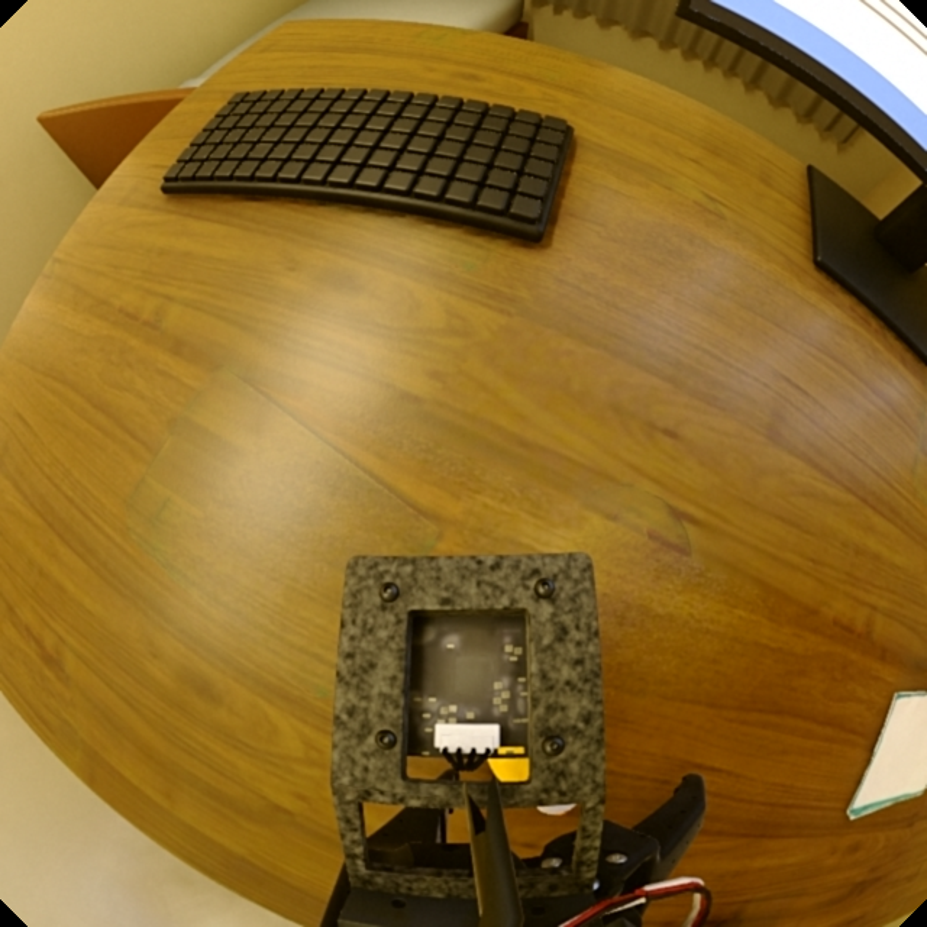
Need to align with the surface at column 300, row 552: what's my horizontal and vertical correction in meters?
=> Left by 0.090m, up by 0.083m
Vertically, in the tool's frame, how far is it from the tool tip's line to the keyboard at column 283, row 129 in meters?
=> Up by 0.362m
Along the approach axis, how far is the surface at column 330, row 556 ahead of the jaws in meters?
=> ~0.046m
What planar move lines the claw up with the surface at column 680, row 212, no forward motion in meters?
=> Right by 0.135m, up by 0.299m
What's the sideways correction so the jaws line up with the keyboard in meters?
=> Left by 0.139m
The surface at column 330, row 556 relative to the end effector axis, up/down, as seen from the wrist camera in meters?
=> Up by 0.081m
How far ahead of your fingertips is the keyboard, counting only the way the gripper faces in meters?
=> ~0.043m
